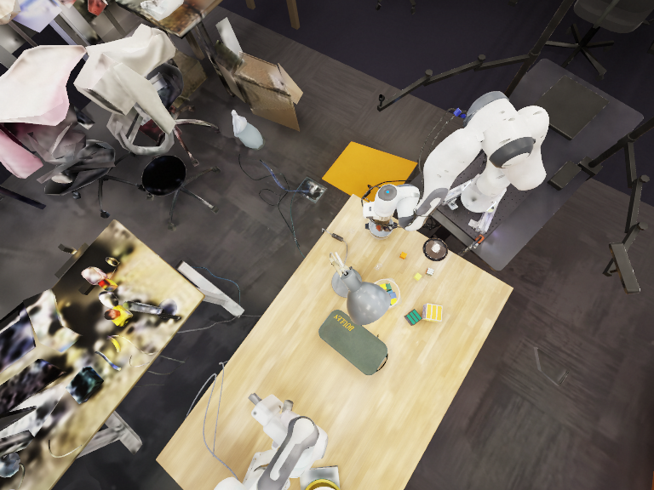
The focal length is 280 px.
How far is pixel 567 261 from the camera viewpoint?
205.8 cm

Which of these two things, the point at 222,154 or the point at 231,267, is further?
the point at 222,154

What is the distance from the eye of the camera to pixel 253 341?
1357mm

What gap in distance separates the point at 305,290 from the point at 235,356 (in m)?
0.450

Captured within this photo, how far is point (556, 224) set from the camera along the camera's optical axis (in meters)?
2.146

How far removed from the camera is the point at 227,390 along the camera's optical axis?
130.2 centimetres

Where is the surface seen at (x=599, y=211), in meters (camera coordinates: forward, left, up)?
(2.148, -2.072, 0.256)

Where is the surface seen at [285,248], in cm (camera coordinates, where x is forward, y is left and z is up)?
(226.9, 33.2, -3.1)

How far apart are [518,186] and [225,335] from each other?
201.7 cm

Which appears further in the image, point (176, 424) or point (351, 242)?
point (176, 424)

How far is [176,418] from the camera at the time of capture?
6.444ft

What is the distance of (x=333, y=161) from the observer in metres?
2.475

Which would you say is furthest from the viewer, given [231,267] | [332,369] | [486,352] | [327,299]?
[231,267]

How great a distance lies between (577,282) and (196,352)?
280.3 centimetres

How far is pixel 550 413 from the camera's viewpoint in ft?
5.873

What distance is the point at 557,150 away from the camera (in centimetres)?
146.5

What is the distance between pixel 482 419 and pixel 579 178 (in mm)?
1535
